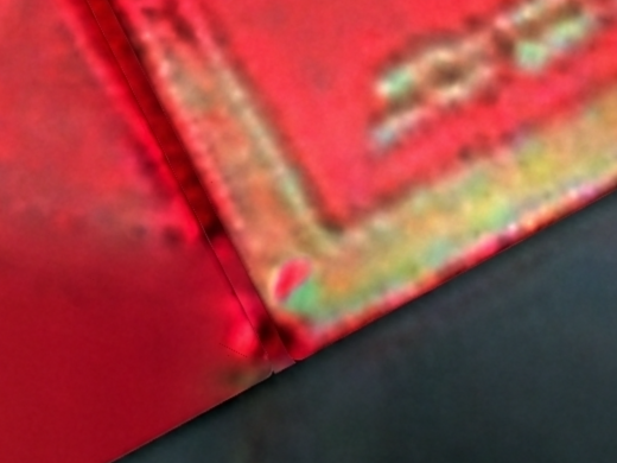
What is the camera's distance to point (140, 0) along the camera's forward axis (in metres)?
0.150

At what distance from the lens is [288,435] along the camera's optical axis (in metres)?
0.139

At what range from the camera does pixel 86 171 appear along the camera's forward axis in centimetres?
14.3

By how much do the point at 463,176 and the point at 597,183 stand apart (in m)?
0.029

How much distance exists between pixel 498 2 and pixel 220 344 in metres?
0.099

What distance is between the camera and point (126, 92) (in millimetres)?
146

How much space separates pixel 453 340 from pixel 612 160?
53 millimetres

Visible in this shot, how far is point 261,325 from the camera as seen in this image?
0.139 metres

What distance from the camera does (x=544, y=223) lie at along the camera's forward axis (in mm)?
139

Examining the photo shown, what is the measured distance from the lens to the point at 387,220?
0.140 metres

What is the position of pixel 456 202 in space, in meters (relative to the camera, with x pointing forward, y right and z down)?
(0.140, 0.032, -0.006)

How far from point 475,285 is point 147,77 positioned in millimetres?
88

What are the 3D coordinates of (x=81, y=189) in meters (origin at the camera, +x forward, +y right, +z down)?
(0.143, -0.050, -0.009)

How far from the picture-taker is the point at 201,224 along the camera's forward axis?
0.142 meters

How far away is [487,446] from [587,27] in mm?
96

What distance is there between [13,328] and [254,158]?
6.3 centimetres

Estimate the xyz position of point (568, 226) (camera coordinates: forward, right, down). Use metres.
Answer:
(0.145, 0.059, -0.001)

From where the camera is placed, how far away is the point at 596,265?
0.471ft
